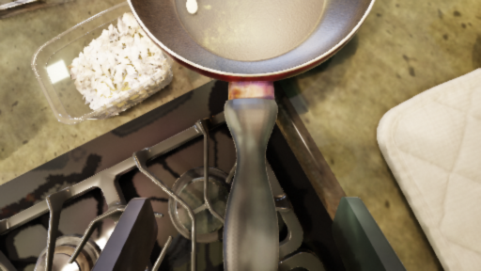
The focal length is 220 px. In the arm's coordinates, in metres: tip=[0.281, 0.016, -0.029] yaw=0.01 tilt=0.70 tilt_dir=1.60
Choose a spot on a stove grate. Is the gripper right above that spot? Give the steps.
Stove grate: at (147, 154)
Where the gripper would land: (245, 189)
Error right in the image: about -0.145 m
Error up in the image: about 0.031 m
Image right, in the arm's axes = (cos(yaw), sin(yaw)) = (cos(0.01), sin(0.01)) = (1.000, 0.010)
Image up, in the arm's axes = (-sin(yaw), cos(yaw)) = (-0.010, 1.000)
Move = error right * image right + error up * image up = -0.145 * (1.000, 0.010) + 0.031 * (-0.010, 1.000) = (-0.145, 0.030) m
Target = tip + move = (0.281, 0.016) + (-0.145, 0.030) = (0.136, 0.046) m
Distance to move = sqrt((-0.145)^2 + 0.030^2) = 0.148 m
Lined up (within 0.02 m)? 0.148 >= 0.02, so no
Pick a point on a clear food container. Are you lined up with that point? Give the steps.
Clear food container: at (56, 82)
Where the gripper would land: (245, 189)
Error right in the image: about -0.287 m
Error up in the image: about 0.142 m
Image right, in the arm's axes = (cos(yaw), sin(yaw)) = (cos(0.01), sin(0.01)) = (1.000, 0.010)
Image up, in the arm's axes = (-sin(yaw), cos(yaw)) = (-0.010, 1.000)
Move = error right * image right + error up * image up = -0.287 * (1.000, 0.010) + 0.142 * (-0.010, 1.000) = (-0.288, 0.139) m
Target = tip + move = (0.281, 0.016) + (-0.288, 0.139) = (-0.007, 0.155) m
Distance to move = sqrt((-0.288)^2 + 0.139^2) = 0.320 m
Lined up (within 0.02 m)? 0.320 >= 0.02, so no
